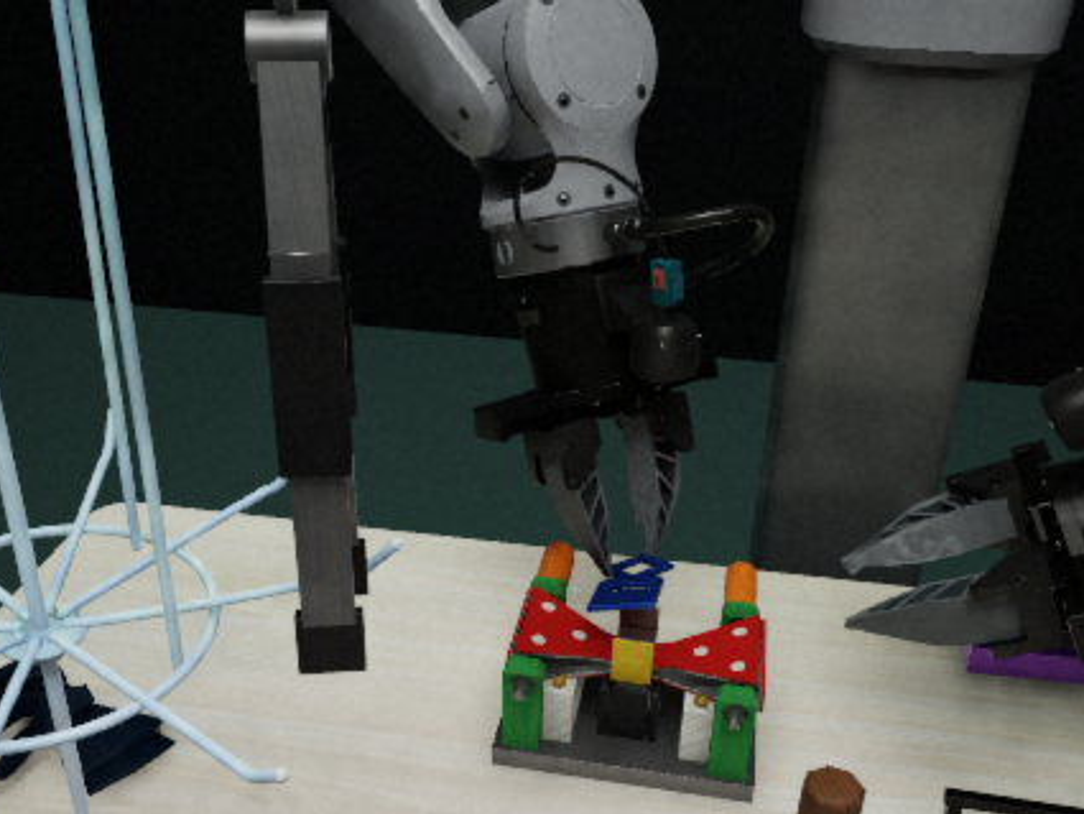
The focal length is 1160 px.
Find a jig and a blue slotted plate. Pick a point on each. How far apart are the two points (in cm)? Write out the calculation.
Jig: at (664, 746), depth ≈ 58.2 cm
Blue slotted plate: at (649, 590), depth ≈ 57.5 cm
Difference in the image plane ≈ 7.9 cm
Depth difference = 58.2 − 57.5 = 0.7 cm
Total distance = √(difference in the image plane² + depth difference²) = √(7.9² + 0.7²) = 7.9 cm
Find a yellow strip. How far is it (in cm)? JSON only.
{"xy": [633, 667], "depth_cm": 57.2}
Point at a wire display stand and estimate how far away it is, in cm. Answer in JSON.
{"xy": [49, 621], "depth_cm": 34.7}
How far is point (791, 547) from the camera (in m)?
0.851
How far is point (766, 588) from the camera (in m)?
0.725
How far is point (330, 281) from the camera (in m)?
0.269
